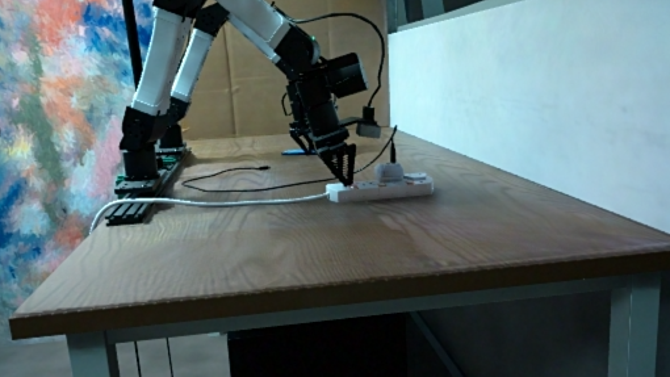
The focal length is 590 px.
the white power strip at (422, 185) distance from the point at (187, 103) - 0.80 metres
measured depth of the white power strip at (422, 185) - 1.10 metres
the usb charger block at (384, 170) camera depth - 1.10 metres
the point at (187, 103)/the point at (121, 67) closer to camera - The point at (187, 103)
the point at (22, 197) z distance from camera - 2.22 metres
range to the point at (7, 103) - 2.15 metres
